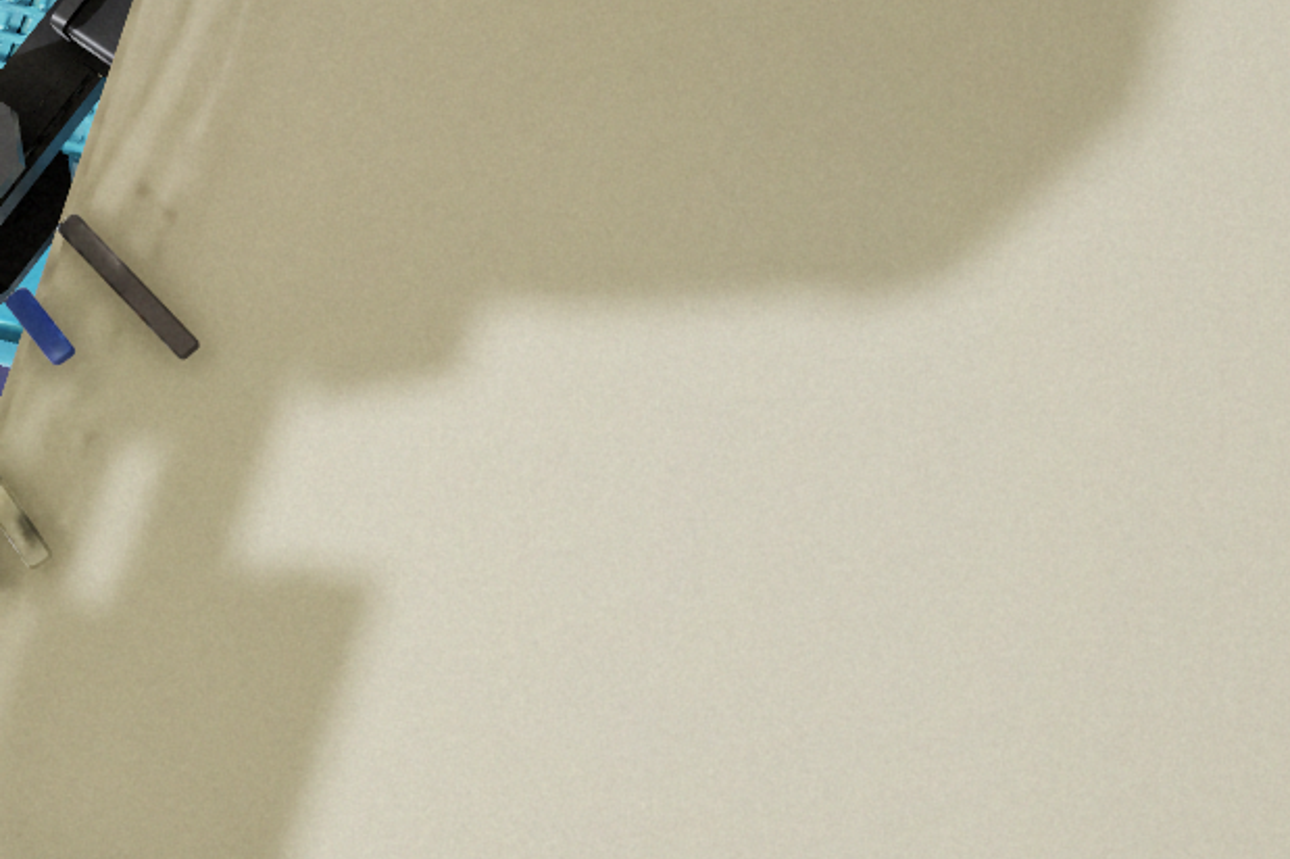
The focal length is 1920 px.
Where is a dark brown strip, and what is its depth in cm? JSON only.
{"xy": [94, 244], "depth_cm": 29.6}
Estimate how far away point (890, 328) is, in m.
0.31
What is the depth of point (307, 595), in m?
0.29
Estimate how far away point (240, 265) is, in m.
0.30
